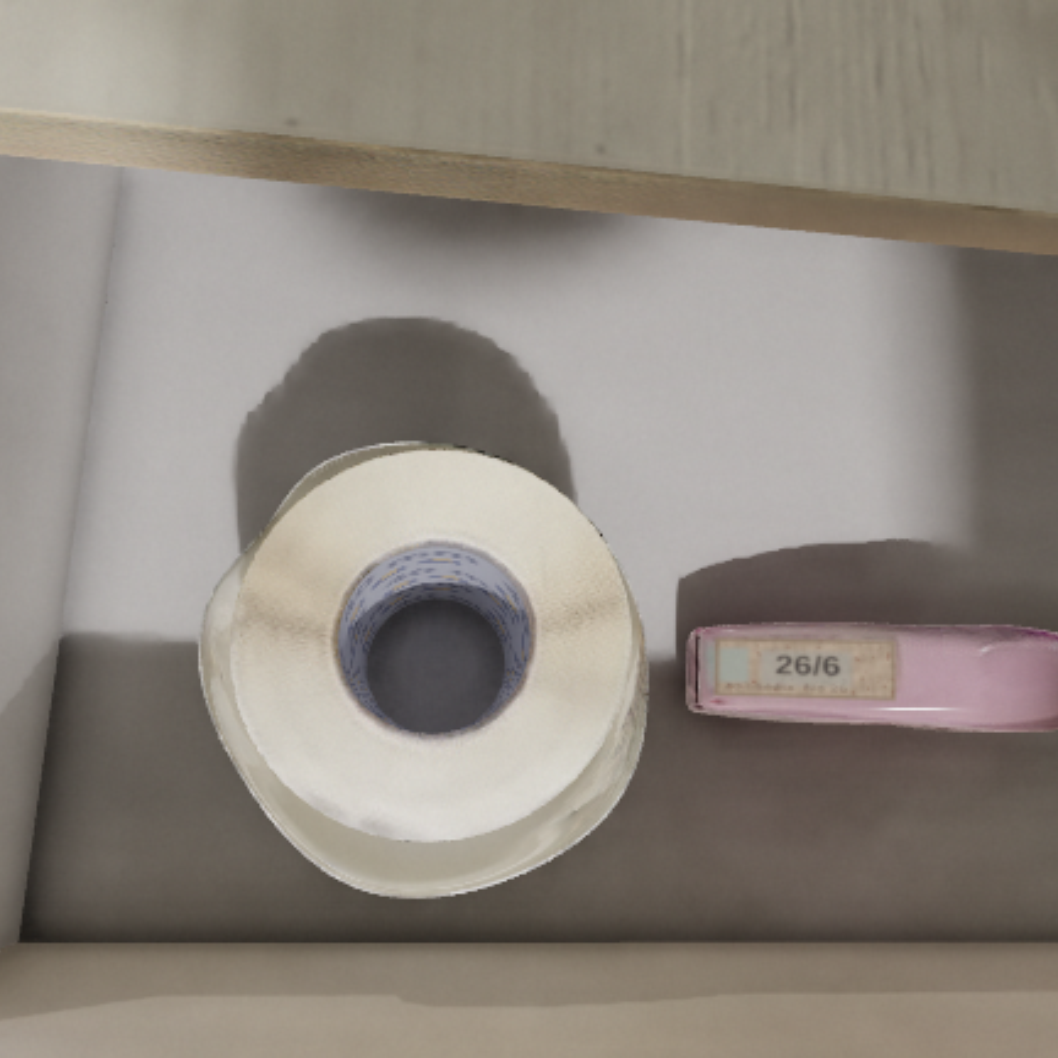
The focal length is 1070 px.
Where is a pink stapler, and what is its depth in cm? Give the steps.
Pixel: (838, 674)
Edges: (894, 724), (896, 624)
Apparent size = √((896 − 894)² + (724 − 624)²) = 100 px
True size ≈ 2.6 cm
Distance = focal length × true size ÷ apparent size = 1070 × 2.6 ÷ 100 = 27.8 cm
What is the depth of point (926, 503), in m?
0.336
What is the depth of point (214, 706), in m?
0.221
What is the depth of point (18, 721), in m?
0.268
